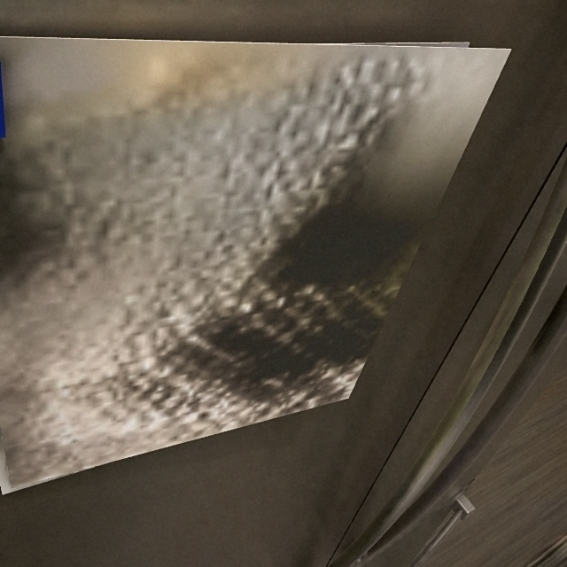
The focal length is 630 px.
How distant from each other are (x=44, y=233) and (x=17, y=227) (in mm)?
10

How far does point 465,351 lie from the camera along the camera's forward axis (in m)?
0.597

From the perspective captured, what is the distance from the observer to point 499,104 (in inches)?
13.84

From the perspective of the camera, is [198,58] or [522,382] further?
[522,382]

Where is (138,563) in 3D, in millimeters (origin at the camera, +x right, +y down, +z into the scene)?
(-120, 231, 522)

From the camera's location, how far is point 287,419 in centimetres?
48.2

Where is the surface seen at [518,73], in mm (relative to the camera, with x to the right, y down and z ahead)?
(127, -114, 342)

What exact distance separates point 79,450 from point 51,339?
9.5 centimetres

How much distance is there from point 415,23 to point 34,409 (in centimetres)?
25.3

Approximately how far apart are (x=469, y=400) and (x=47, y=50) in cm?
40.2

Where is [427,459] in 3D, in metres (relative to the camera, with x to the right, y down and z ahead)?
(0.125, 0.152, 0.548)

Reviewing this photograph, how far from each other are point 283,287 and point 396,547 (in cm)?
94.1

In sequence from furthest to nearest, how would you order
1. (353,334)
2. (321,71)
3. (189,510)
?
(189,510), (353,334), (321,71)

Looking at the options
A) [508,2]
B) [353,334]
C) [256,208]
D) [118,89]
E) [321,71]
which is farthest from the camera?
[353,334]

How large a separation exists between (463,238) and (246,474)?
0.253 metres

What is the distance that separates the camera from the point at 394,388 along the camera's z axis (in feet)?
1.831

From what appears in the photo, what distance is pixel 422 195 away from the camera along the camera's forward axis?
31.2cm

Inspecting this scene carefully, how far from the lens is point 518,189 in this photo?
0.433 meters

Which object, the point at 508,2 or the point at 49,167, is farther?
the point at 508,2

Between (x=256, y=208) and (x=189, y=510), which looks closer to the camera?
(x=256, y=208)

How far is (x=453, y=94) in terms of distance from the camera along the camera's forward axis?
27.2 centimetres

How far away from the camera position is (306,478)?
59.2cm

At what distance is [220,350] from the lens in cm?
33.6
